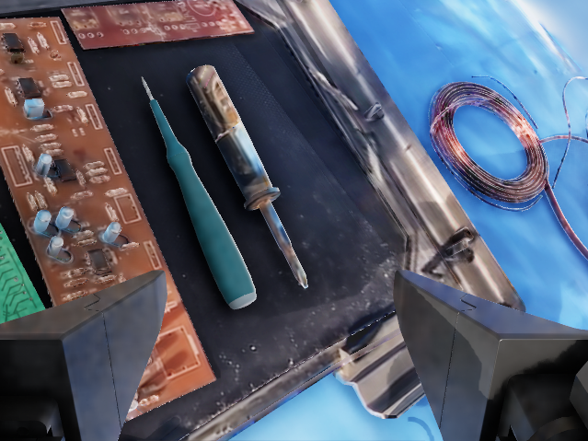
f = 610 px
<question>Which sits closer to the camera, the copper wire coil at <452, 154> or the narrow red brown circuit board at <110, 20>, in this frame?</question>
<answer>the narrow red brown circuit board</answer>
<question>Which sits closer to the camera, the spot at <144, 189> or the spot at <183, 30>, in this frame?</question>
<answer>the spot at <144, 189></answer>
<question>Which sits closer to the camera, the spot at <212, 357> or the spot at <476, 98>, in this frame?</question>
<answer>the spot at <212, 357></answer>
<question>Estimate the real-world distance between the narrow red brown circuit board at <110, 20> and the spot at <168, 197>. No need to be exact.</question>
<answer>roughly 10 cm</answer>
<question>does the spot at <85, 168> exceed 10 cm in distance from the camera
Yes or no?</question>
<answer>yes</answer>
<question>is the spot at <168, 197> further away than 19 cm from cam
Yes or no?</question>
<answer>yes</answer>
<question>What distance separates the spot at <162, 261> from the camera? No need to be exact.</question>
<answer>roughly 28 cm</answer>
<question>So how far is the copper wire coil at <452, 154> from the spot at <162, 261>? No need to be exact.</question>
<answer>roughly 23 cm</answer>
